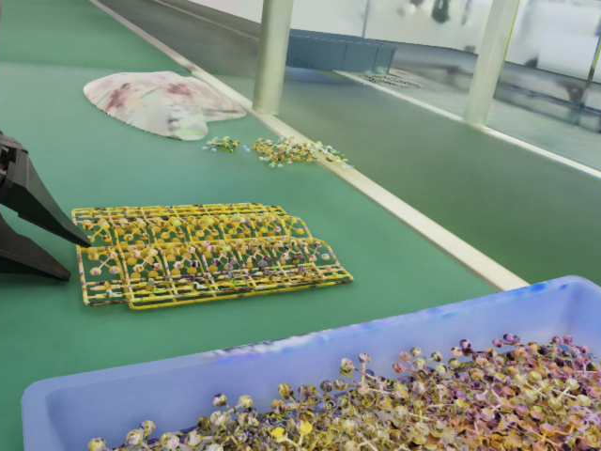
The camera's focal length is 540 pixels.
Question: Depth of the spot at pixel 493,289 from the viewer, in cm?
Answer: 58.9

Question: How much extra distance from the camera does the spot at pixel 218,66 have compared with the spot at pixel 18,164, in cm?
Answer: 129.6

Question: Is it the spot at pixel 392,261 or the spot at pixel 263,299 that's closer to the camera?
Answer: spot at pixel 263,299

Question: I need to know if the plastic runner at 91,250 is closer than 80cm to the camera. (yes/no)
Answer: yes

